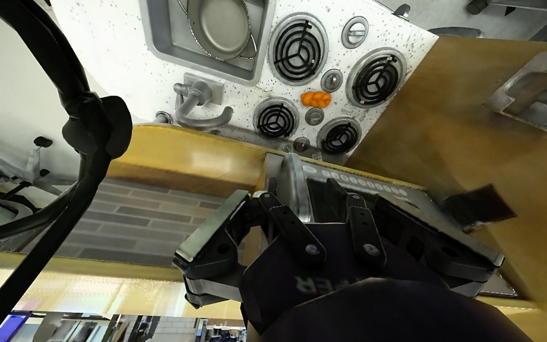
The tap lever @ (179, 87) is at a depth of 37.2 centimetres.
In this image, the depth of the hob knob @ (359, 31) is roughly 33.1 centimetres.
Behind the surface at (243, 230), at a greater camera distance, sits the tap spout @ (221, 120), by 17.7 centimetres.
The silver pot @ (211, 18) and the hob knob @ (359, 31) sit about 32.9 centimetres from each other.
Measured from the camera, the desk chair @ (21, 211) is 98.2 centimetres away.
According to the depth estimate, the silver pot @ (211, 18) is 38.2 centimetres from the camera.
